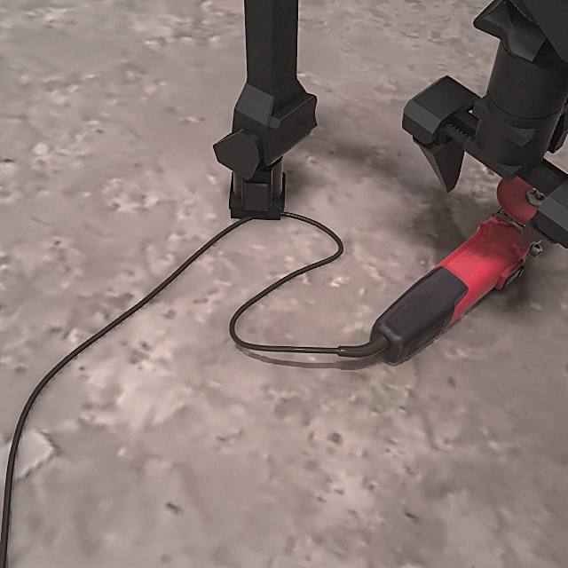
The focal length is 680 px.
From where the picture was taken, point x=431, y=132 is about 57.4 centimeters away.
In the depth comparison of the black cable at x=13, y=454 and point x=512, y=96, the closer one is point x=512, y=96.
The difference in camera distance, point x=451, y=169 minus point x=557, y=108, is 13.8 centimeters.
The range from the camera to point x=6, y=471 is 59.5 centimeters.
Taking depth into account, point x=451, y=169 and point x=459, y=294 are 12.7 centimeters apart.
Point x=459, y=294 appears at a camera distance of 67.5 centimeters.
